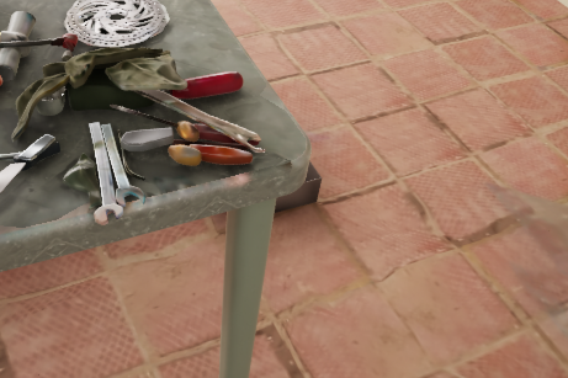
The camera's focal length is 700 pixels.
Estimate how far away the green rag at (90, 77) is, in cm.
97.8
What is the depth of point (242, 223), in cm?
102.4
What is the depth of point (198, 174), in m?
0.889
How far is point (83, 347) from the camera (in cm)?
144.2
